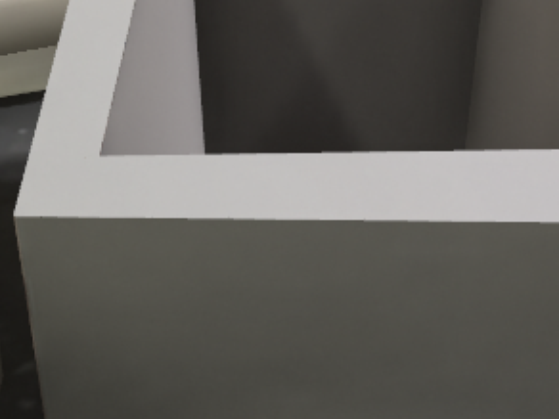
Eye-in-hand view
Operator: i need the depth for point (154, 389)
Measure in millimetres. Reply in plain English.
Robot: In camera coordinates, point (154, 389) has a depth of 97 mm.
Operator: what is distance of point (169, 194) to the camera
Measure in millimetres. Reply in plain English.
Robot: Point (169, 194) appears at a camera distance of 87 mm.
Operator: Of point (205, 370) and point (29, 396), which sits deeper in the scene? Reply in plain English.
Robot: Between point (205, 370) and point (29, 396), the greater distance from the camera belongs to point (29, 396).
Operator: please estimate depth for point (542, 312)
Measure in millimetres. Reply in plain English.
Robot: Relative to the camera, point (542, 312) sits at a depth of 89 mm.
